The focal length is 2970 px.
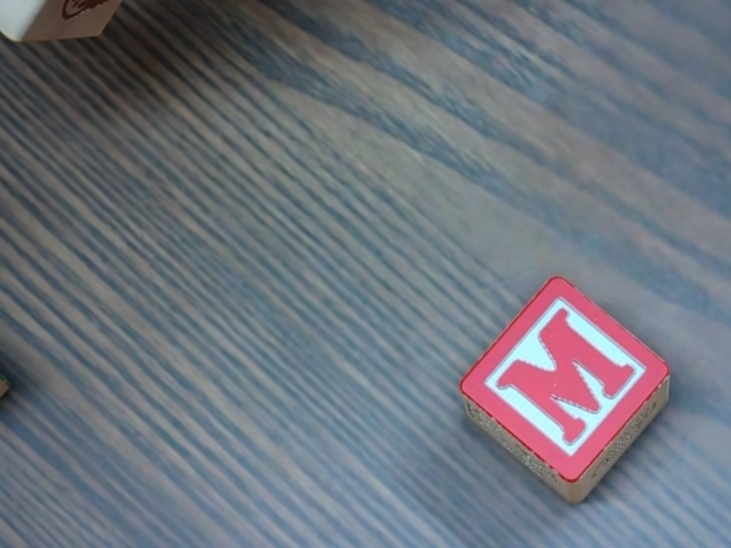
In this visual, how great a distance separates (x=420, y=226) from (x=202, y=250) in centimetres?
4.5

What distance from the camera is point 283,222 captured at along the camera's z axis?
61.5 centimetres

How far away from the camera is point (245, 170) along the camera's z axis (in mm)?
618

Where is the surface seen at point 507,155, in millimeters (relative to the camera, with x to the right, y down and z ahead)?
(29, -24, 614)

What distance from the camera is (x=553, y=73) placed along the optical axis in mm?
617

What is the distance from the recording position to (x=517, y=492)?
599 millimetres

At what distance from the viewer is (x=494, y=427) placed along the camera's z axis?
581 mm

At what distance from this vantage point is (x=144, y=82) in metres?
0.624

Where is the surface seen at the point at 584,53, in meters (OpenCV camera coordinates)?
(0.045, -0.046, 0.618)

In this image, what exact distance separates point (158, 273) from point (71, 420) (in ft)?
0.116

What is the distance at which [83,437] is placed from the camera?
0.609 meters

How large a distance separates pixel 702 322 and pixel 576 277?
2.7 centimetres

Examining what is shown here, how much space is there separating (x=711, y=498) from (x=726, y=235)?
54 millimetres

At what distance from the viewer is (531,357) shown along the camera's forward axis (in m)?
0.574

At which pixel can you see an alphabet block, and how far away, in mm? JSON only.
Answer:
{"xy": [555, 424], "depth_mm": 571}
